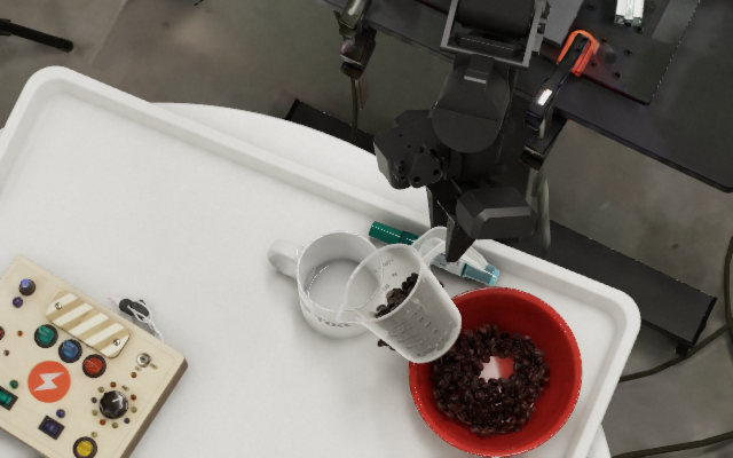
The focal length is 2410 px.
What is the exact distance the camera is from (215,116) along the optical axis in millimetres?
2400

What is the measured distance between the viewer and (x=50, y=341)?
230.0 cm

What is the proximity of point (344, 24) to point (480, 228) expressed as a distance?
12.69 inches

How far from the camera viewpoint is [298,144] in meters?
2.390

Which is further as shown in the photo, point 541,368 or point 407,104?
point 407,104

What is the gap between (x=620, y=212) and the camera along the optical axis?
3.124 meters

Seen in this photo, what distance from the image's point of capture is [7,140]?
2364 mm

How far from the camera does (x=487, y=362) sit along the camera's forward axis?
2311 millimetres

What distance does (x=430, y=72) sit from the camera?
10.438 ft

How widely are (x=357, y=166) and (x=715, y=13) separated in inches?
14.94

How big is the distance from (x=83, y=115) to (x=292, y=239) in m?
0.247

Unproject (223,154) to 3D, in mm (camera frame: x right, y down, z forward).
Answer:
(-140, -74, 2373)

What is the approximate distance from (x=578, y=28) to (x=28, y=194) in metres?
0.564

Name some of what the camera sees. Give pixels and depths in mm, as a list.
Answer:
- clear jug (420, 332): 2163 mm

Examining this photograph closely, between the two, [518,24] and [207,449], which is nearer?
[518,24]

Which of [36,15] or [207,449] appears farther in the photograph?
[36,15]

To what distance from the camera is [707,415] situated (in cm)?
304.8

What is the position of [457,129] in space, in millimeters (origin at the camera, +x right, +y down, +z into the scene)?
(75, -82, 1997)
